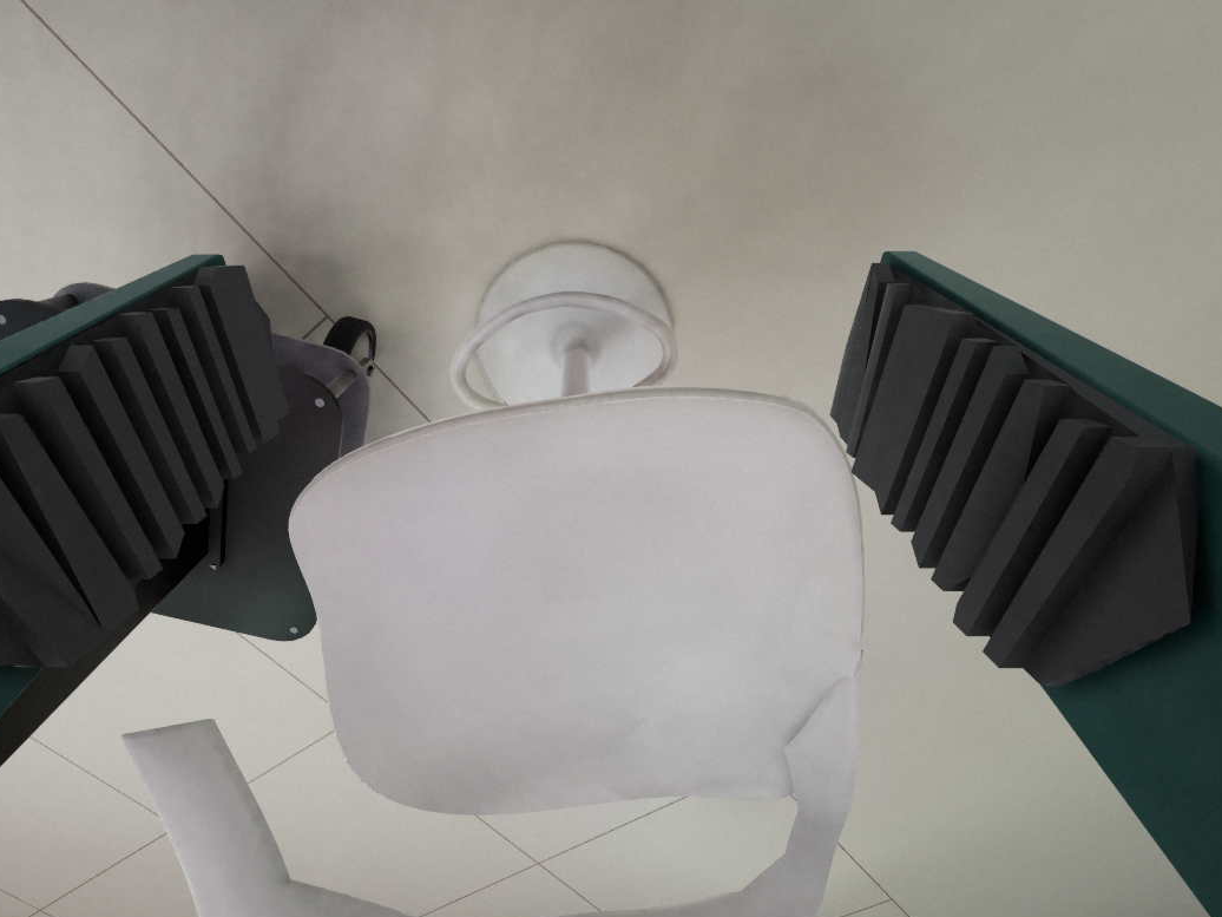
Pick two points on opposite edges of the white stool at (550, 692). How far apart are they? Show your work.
Real size ~ 46.8 cm
Edge pixels: (294, 503), (823, 895)
Apparent size = sqrt((823 - 294)**2 + (895 - 503)**2) = 658 px
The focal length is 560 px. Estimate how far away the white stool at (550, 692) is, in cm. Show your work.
Distance from the camera = focal length * real size / apparent size = 560 * 46.8 / 658 = 39.8 cm
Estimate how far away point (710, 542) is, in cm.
40.3
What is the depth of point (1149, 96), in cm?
90.6
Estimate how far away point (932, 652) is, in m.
1.381
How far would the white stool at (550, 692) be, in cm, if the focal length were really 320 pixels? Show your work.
Distance from the camera = focal length * real size / apparent size = 320 * 46.8 / 658 = 22.8 cm
